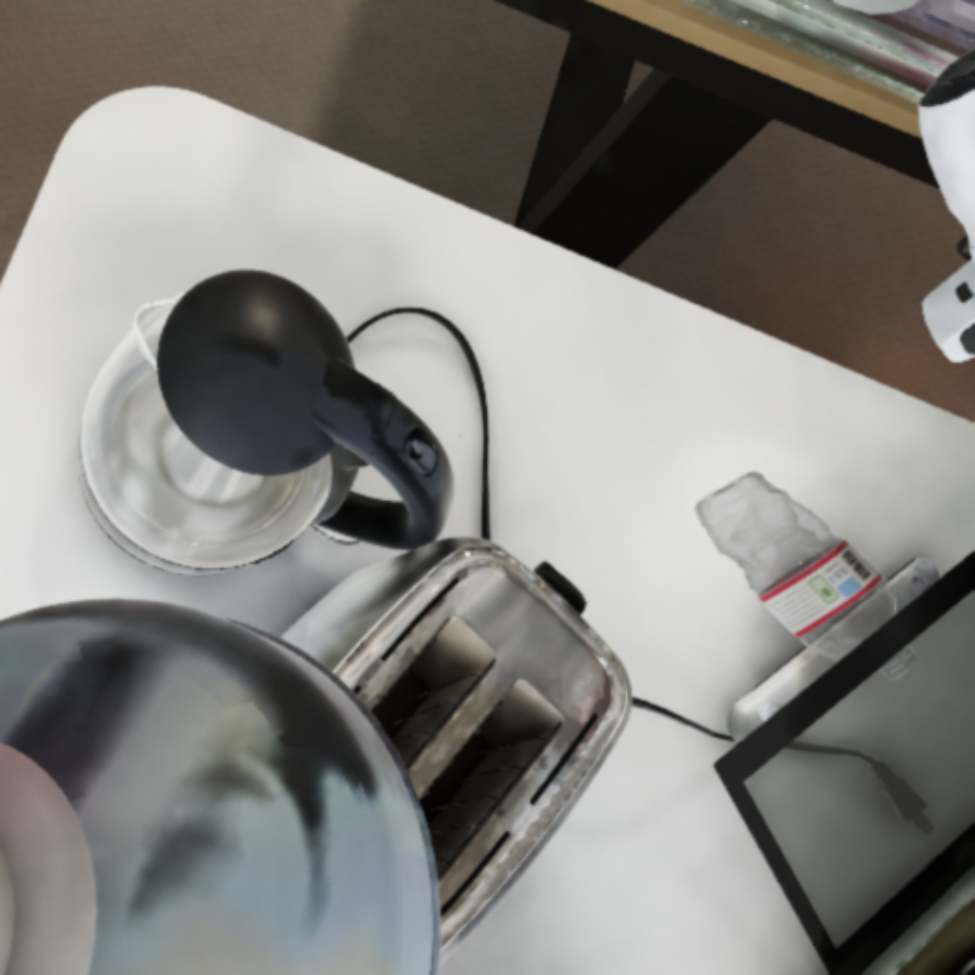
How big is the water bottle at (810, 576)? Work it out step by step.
True span ≈ 13.9 cm
Edge pixels: (721, 487), (868, 634)
Apparent span = sqrt((868 - 721)^2 + (634 - 487)^2) = 208 px
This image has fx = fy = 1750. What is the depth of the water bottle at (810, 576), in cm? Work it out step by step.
Distance = focal length * true span / apparent span = 1750 * 13.9 / 208 = 116.9 cm
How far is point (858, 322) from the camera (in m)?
2.217
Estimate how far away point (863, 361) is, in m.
2.200
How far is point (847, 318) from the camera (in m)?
2.214
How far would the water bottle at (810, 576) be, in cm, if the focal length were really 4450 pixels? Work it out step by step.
Distance = focal length * true span / apparent span = 4450 * 13.9 / 208 = 297.4 cm
